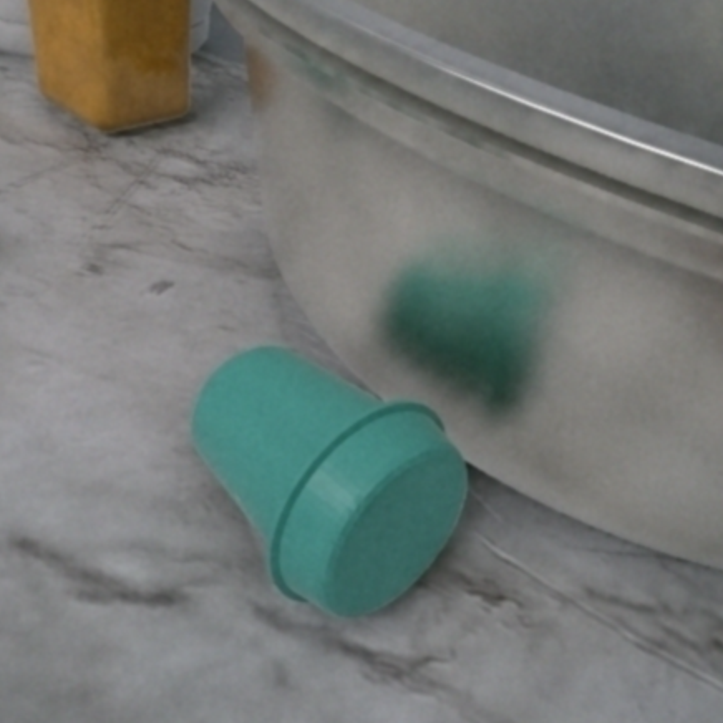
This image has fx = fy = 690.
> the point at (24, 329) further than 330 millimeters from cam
No.
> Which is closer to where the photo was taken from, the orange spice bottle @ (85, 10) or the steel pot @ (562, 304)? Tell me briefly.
The steel pot is closer to the camera.
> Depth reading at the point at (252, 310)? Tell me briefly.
The camera is 176 millimeters from the point at (252, 310).
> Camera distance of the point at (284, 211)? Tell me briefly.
About 143 millimeters from the camera.
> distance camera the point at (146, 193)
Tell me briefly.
It's roughly 213 millimeters from the lens.
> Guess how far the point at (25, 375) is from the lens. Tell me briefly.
Maybe 147 millimeters.
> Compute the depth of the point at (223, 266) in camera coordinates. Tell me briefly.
The point at (223, 266) sits about 189 millimeters away.
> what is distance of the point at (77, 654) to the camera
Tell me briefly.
Looks like 105 millimeters.
